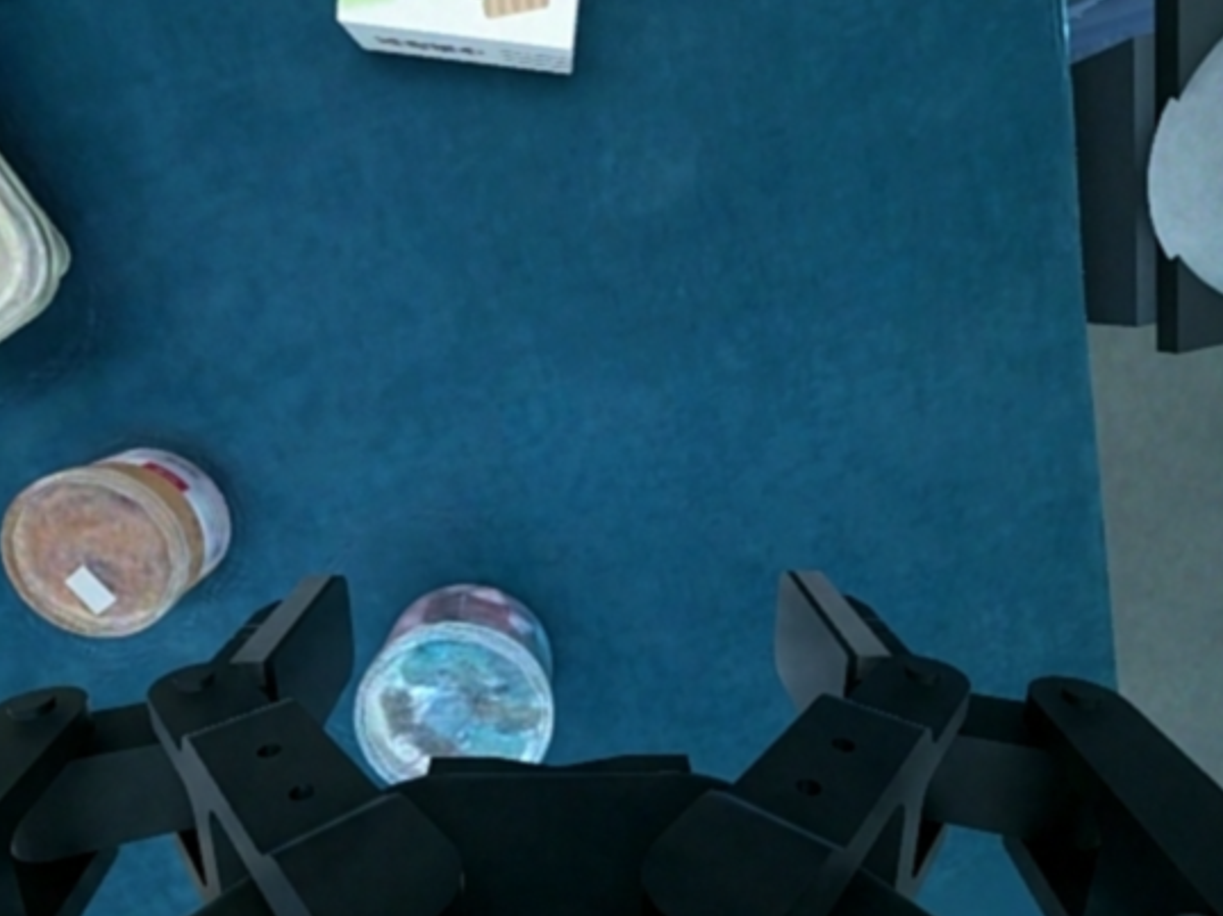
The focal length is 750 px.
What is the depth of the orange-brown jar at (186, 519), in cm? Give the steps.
Physical size ~ 7.2 cm
Endpoints: (133, 450), (219, 561)
Size in pixels = sqrt((219 - 133)**2 + (561 - 450)**2) = 140 px
Depth = focal length * physical size / size in pixels = 750 * 7.2 / 140 = 38.6 cm
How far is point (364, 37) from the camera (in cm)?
33.7
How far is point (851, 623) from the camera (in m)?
0.122
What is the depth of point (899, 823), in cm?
8.4
